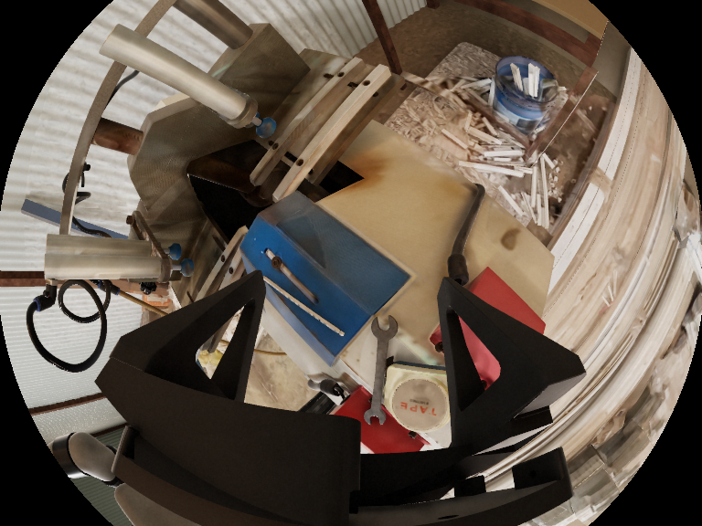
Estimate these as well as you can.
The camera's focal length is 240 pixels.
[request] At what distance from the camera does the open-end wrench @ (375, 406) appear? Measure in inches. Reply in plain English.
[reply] That's 8.5 inches.
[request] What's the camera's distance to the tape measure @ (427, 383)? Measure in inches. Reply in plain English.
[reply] Depth: 6.8 inches.
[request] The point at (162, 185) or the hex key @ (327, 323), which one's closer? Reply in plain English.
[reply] The hex key @ (327, 323), by the look of it.
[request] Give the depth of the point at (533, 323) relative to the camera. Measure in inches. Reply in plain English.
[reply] Roughly 7.6 inches from the viewpoint.
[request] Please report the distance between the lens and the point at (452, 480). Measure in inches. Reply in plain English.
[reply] It's 2.4 inches away.
